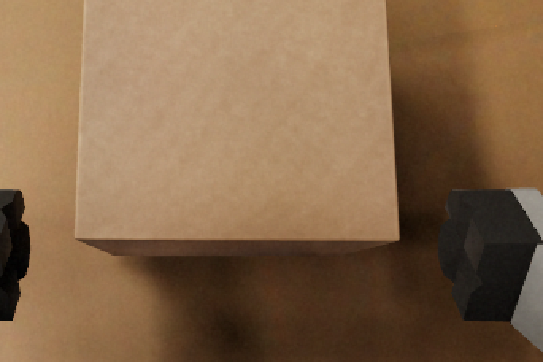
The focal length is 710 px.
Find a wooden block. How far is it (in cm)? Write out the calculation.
Position in the image: (189, 62)
Edge pixels: (79, 97), (392, 99)
Apparent span = √((392 − 79)² + (99 − 97)²) = 313 px
True span ≈ 5.9 cm
Distance = focal length × true span ÷ apparent span = 710 × 5.9 ÷ 313 = 13.4 cm
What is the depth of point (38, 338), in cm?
18.2
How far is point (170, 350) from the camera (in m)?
0.181
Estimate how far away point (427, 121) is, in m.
0.195
